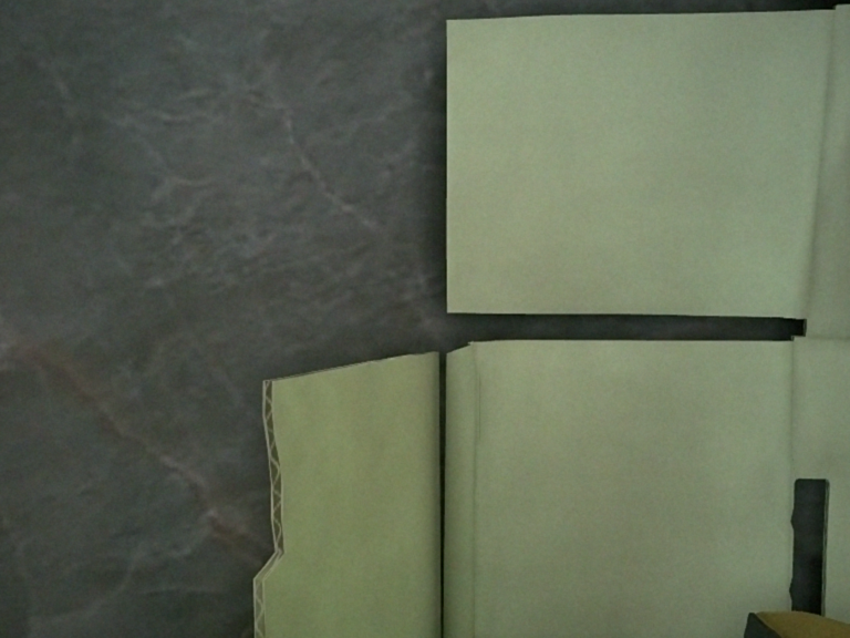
I'm aiming for point (151, 484): left or right from here?
=> Relative to the end effector, point (151, 484) falls on the left.
Is the gripper to the left of point (662, 229) in the image? Reply YES or NO.
=> YES
teleop check: sideways distance from claw to point (680, 585) in inches? A rough figure will do.
=> With respect to the gripper tips, the lateral displacement of point (680, 585) is 1 in to the right.
Compute the distance along the gripper's forward axis from the finger tips to point (151, 484). In inches, please. A rough figure will do.
=> The axial distance from the jaws to point (151, 484) is 1 in.
